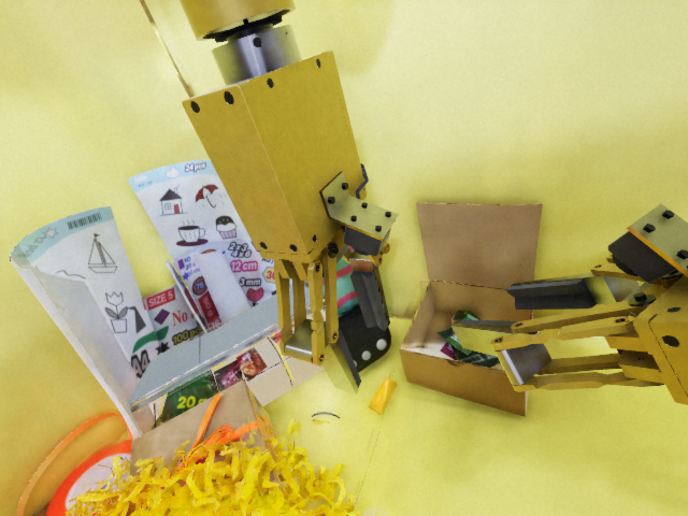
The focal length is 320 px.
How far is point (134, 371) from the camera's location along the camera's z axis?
36.3 centimetres

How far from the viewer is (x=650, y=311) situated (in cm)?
13.5

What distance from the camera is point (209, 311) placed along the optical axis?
44.0 centimetres

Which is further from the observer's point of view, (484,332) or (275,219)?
(484,332)

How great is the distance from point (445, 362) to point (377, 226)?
174 mm

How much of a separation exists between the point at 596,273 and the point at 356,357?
0.234 m

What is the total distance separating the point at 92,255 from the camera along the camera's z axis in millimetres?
317

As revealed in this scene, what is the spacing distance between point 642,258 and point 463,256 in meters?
0.190

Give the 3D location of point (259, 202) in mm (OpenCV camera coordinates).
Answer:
(-44, -29, 168)

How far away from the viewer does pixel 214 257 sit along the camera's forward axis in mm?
393

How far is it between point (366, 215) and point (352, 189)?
0.028 metres

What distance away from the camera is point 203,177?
0.387m

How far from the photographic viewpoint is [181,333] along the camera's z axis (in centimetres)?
42.4

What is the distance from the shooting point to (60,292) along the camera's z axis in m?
0.279

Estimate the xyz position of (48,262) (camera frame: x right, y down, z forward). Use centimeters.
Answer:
(-25.4, 0.4, 27.4)

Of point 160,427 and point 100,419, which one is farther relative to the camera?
point 100,419

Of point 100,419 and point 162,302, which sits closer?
point 100,419
